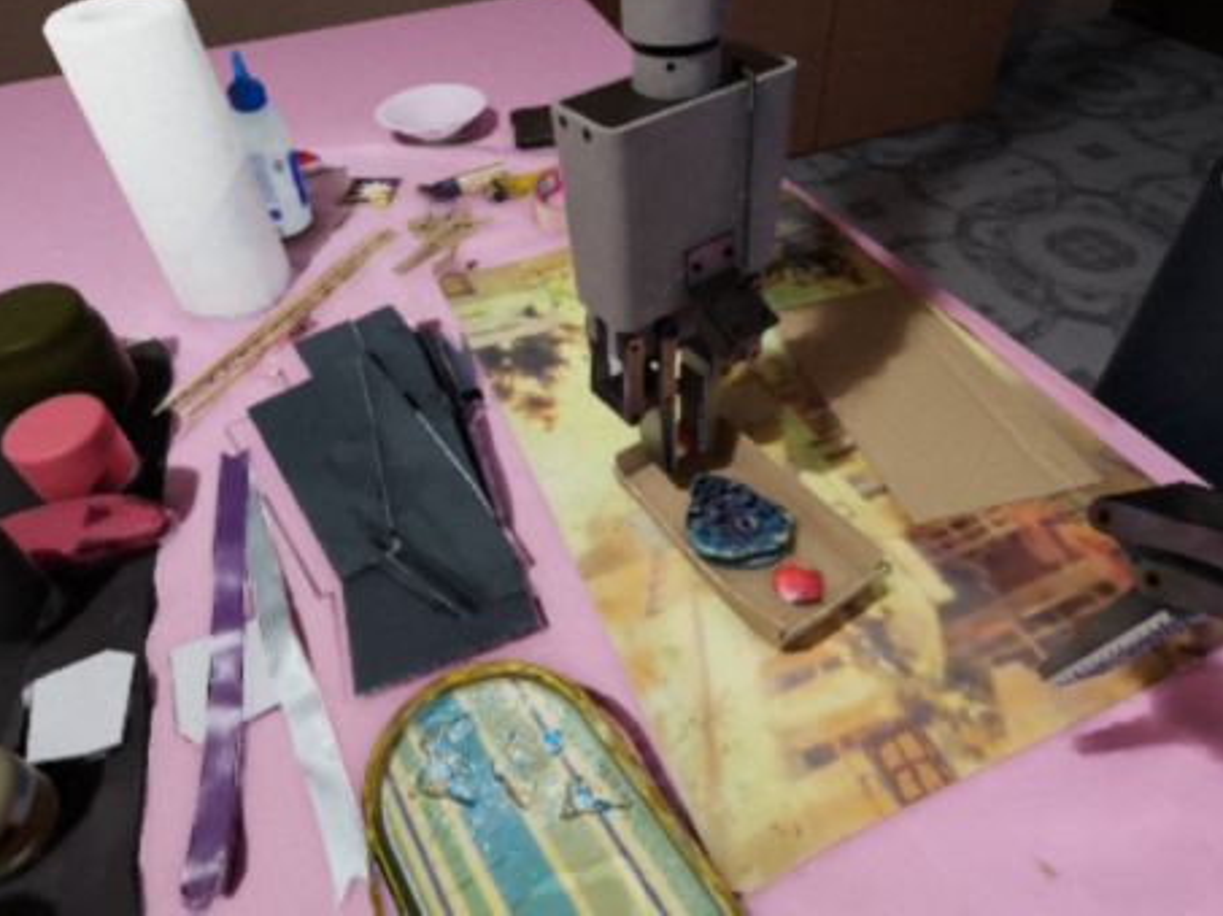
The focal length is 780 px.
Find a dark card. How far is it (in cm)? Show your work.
Position in the image: (319, 466)
Edge pixels: (291, 495), (377, 448)
Span in pixels = √((377 - 291)² + (495 - 448)²) = 98 px
Actual span ≈ 5.7 cm
Distance = focal length × actual span / span in pixels = 780 × 5.7 / 98 = 45.4 cm
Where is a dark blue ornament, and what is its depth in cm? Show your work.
Position in the image: (741, 536)
Edge pixels: (686, 514), (790, 535)
Span in pixels = √((790 - 686)² + (535 - 514)²) = 106 px
Actual span ≈ 5.6 cm
Distance = focal length × actual span / span in pixels = 780 × 5.6 / 106 = 41.2 cm
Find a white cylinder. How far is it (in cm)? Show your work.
Position in the image: (211, 179)
Edge pixels: (118, 178), (231, 121)
Span in pixels = √((231 - 118)² + (178 - 121)²) = 127 px
Actual span ≈ 8.7 cm
Distance = focal length × actual span / span in pixels = 780 × 8.7 / 127 = 53.4 cm
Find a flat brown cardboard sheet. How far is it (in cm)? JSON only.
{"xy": [857, 347], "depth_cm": 54.8}
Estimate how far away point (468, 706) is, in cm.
37.8
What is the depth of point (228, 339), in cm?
60.9
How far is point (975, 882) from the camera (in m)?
0.316
